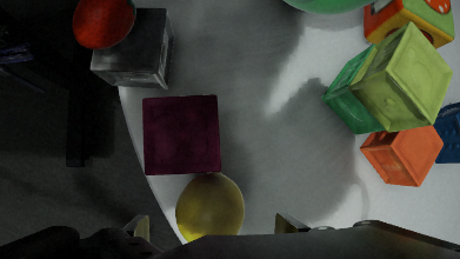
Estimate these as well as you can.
<question>From the wrist camera view, how far is pixel (342, 80) from the fingertips?</question>
<answer>169 mm</answer>
<question>After going 20 mm forward, am I still short of the pink cube near (190, 131)?</question>
<answer>yep</answer>
<question>Can you tell me the distance from the gripper's fingers to pixel (248, 167)?</question>
<answer>99 mm</answer>
